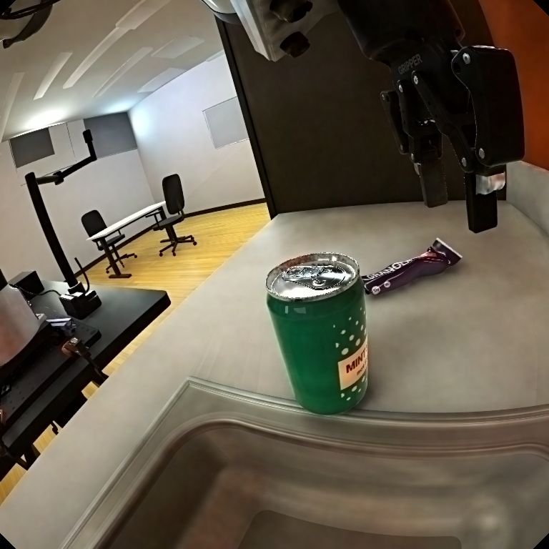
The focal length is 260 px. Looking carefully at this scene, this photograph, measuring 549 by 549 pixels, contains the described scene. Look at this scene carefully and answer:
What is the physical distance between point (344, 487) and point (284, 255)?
348 millimetres

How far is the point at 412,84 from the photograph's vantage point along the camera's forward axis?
0.12 m

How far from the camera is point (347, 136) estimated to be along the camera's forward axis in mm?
516

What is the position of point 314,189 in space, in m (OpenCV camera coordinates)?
(0.100, -0.211, 0.615)

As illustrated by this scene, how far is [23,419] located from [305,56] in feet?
2.83

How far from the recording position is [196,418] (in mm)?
187

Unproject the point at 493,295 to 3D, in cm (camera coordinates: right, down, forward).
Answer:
(23.8, 2.3, 21.1)

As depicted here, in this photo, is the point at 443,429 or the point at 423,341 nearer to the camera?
the point at 443,429

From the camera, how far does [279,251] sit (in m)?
0.46

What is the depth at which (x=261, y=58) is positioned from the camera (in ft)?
1.56

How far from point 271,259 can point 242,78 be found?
48.1cm

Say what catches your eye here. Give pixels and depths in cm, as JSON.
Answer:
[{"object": "purple snack bar", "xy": [404, 274], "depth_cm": 26.6}, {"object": "green soda can", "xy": [317, 341], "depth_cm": 12.8}]

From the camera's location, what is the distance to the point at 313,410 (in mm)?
161

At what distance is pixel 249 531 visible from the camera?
0.539 ft

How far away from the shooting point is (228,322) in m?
0.30

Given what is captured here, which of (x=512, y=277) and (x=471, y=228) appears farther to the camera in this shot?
(x=512, y=277)

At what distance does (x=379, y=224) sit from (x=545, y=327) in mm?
345

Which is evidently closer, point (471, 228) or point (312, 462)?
point (471, 228)
